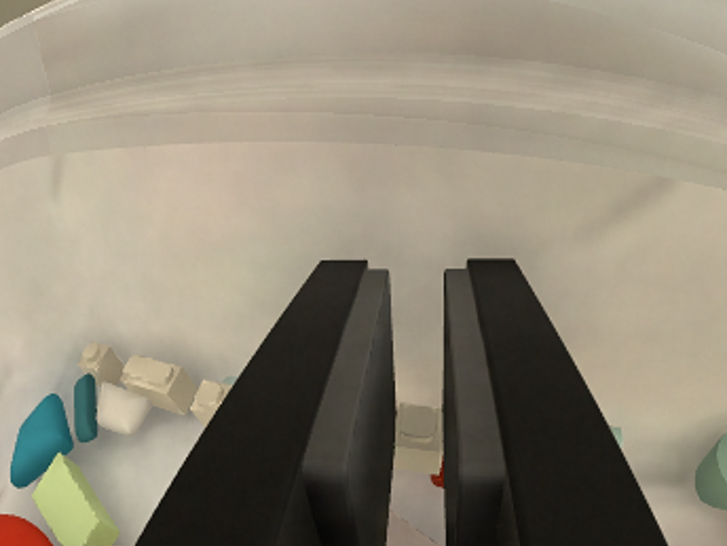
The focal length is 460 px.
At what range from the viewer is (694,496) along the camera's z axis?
6.9 cm

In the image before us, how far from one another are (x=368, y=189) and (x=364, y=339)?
0.078ft

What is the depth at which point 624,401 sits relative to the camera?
2.83 inches

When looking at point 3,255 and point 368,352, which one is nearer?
point 368,352

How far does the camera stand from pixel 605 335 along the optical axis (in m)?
0.063

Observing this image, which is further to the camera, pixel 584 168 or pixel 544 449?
pixel 584 168

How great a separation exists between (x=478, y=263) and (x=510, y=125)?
0.018 metres

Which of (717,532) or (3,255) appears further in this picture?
(3,255)

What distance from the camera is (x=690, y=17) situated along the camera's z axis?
37mm

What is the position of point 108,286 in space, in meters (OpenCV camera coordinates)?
(-0.058, 0.002, 0.093)

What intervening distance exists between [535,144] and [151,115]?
0.054 metres

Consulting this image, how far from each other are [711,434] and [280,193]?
95mm

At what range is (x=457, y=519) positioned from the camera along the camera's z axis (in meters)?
0.028

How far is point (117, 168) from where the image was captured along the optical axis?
0.227 ft

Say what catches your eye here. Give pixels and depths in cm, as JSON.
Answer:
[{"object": "lime brick", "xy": [70, 525], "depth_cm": 6.9}]

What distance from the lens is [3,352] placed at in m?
0.096

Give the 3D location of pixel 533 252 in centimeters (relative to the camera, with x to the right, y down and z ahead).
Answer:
(2.3, -0.3, 5.8)

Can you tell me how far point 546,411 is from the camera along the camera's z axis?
1.15 inches
